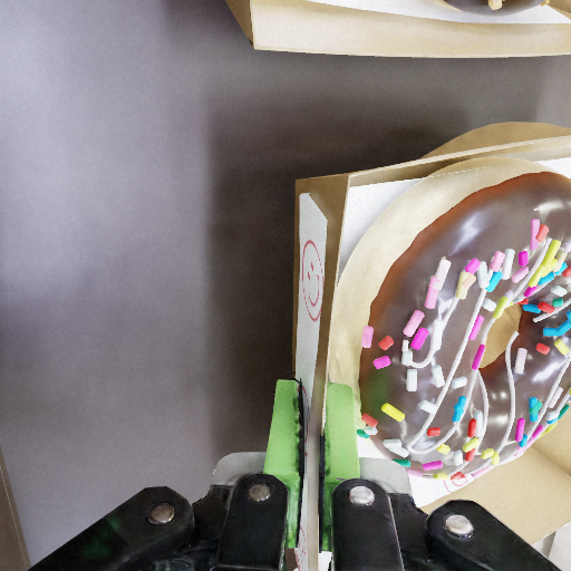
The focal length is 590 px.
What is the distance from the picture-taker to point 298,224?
14.9 cm

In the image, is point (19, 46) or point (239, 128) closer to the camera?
point (19, 46)

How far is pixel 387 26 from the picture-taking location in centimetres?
14.4

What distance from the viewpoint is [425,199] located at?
0.490 ft

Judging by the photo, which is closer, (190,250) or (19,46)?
(19,46)

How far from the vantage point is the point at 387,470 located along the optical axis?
0.132 m

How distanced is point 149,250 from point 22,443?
0.062 m

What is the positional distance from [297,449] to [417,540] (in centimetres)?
3.3

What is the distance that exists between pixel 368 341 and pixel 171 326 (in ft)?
0.191

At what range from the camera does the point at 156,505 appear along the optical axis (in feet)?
0.373

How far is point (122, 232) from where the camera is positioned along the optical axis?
0.492 feet

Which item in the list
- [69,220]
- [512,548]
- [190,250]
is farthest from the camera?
[190,250]

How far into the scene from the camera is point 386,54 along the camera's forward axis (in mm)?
128

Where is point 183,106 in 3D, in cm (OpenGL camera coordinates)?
(-2.5, 4.5, -14.6)

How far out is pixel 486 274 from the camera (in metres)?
0.140

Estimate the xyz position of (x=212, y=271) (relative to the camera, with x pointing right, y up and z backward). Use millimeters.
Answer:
(-21, 4, -168)

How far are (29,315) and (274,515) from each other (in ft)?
0.258
